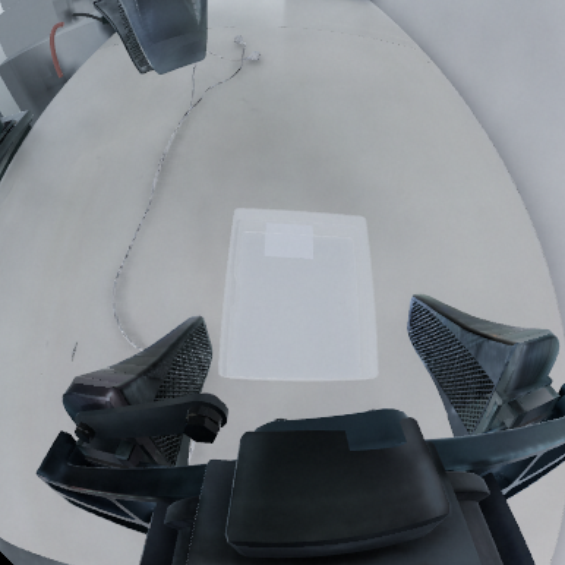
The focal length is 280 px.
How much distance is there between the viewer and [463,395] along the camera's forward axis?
0.08 metres

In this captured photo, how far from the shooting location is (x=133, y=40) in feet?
0.39

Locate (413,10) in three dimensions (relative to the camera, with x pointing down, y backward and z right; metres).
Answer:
(-0.623, -0.371, 0.298)

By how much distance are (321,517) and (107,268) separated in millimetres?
231

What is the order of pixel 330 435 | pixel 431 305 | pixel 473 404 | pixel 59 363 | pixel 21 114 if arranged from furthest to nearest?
1. pixel 21 114
2. pixel 59 363
3. pixel 431 305
4. pixel 473 404
5. pixel 330 435

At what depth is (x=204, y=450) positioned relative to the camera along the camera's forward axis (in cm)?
15.8

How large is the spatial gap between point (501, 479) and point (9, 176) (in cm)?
49.6

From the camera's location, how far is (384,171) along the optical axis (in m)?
0.25

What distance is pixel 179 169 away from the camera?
0.23 metres

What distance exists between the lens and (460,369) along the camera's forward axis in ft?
0.27

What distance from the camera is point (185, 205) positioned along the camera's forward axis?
0.718ft

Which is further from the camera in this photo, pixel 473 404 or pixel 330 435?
pixel 473 404

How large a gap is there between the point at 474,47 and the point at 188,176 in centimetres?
48.5

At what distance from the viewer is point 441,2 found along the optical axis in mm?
277

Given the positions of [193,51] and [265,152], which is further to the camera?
[265,152]

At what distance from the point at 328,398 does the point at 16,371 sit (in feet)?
0.87

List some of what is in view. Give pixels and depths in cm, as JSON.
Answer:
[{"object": "translucent case", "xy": [318, 289], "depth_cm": 16.4}]

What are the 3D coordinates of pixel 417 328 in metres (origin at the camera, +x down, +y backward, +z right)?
(0.021, -0.114, 0.061)
